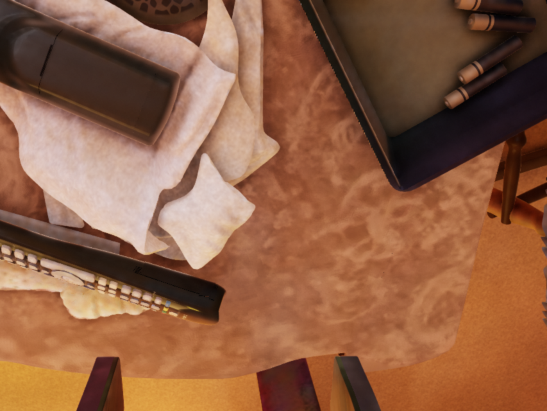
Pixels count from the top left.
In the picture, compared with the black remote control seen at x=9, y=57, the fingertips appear lower.
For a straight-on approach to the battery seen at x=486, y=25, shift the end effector 17.8 centimeters to the right and 10.0 centimeters up.
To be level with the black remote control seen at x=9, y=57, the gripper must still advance 19.1 centimeters.
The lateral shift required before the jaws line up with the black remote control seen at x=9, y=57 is 13.0 centimeters to the left.
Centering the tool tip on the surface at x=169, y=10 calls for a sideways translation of 3.5 centimeters to the left.
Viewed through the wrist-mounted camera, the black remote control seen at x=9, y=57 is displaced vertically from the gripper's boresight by 8.2 centimeters up.
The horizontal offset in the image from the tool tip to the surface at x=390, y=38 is 11.7 centimeters to the right.
